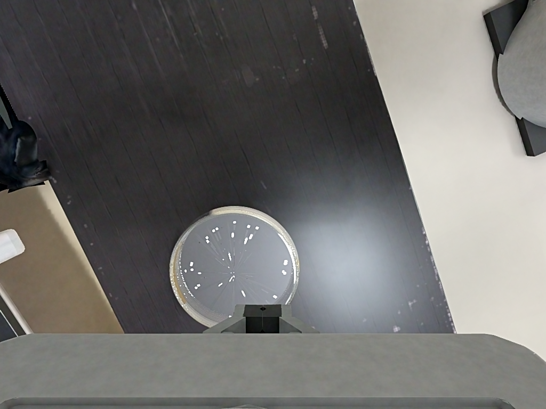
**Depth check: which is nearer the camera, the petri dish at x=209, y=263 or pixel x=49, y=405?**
pixel x=49, y=405

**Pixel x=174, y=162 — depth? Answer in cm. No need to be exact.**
Close to 26 centimetres.

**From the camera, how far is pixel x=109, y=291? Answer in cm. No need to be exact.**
The camera is 28 centimetres from pixel x=109, y=291.

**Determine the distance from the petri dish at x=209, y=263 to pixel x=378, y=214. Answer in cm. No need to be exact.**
About 13 centimetres, straight-line.

